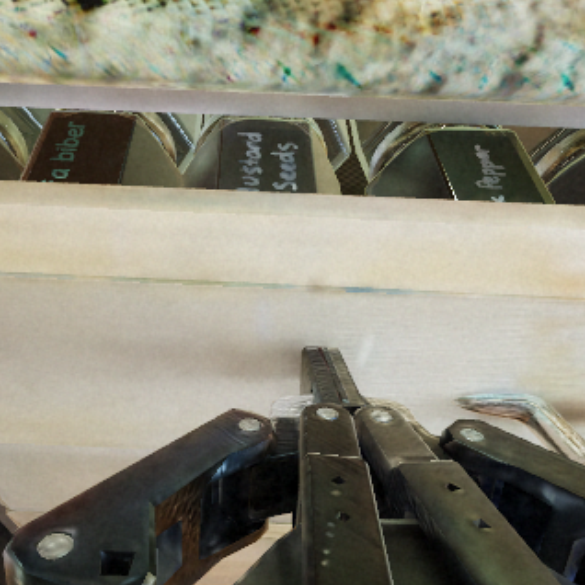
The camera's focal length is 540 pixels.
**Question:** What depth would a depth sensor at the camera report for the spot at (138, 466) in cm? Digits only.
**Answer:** 9.8

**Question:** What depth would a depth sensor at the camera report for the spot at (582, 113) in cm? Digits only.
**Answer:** 21.4

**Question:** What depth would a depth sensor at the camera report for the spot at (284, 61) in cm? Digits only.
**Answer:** 14.7

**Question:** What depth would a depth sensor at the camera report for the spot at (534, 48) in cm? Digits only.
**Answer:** 15.1

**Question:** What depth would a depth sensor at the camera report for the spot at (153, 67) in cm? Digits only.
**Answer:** 14.5

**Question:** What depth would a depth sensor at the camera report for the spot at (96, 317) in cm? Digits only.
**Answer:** 15.1

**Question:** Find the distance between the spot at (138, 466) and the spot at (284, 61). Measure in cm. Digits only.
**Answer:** 11.0

